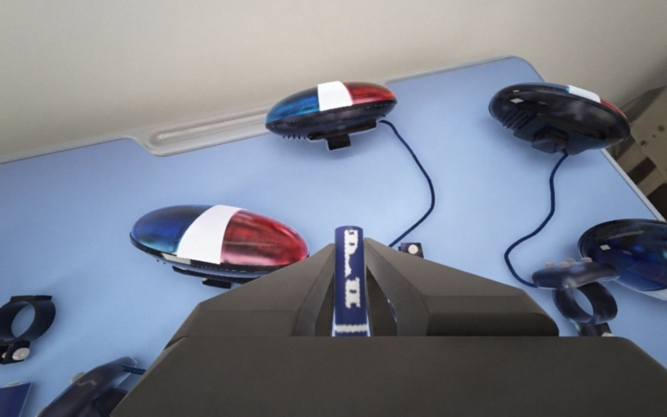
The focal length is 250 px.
Q: distance between the cable at <510, 247> and the point at <94, 388>? Answer: They're about 0.270 m apart.
Q: distance between the point at <196, 259> and the point at <335, 144>? Answer: They're about 0.128 m apart.
Q: distance between the point at <309, 333> and the point at <359, 118>? Answer: They're about 0.167 m apart.
Q: distance between the point at <283, 347> and the point at <242, 212>? Answer: They're about 0.132 m apart.
